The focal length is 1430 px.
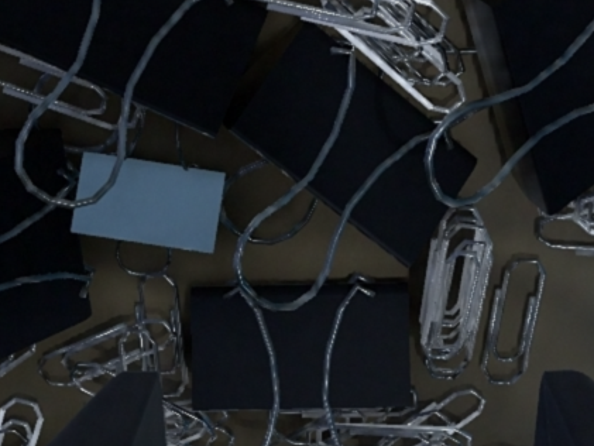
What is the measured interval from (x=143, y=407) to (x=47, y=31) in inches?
3.67

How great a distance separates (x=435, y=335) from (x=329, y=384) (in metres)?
0.017

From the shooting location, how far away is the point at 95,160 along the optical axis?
199mm

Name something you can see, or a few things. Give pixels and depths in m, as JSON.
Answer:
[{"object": "black binder clip", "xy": [98, 16], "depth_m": 0.179}, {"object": "light blue binder clip", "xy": [157, 203], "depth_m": 0.199}]

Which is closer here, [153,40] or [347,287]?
[153,40]

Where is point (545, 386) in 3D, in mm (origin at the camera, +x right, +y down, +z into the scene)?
(17, 11, 99)

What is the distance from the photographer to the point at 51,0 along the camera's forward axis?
178 millimetres

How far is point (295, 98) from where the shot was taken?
0.608 ft

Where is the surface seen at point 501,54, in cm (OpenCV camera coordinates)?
(2.5, -2.1, 17.6)

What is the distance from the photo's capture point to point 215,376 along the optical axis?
0.210 m

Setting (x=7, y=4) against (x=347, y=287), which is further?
(x=347, y=287)

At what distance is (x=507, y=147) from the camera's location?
0.634ft

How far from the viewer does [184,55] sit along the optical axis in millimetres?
182

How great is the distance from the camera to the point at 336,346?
0.210 meters

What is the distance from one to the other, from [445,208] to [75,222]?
5.1 cm

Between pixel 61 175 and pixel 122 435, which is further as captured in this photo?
pixel 61 175

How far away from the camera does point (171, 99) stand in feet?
0.595

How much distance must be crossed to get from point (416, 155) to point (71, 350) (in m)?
0.064
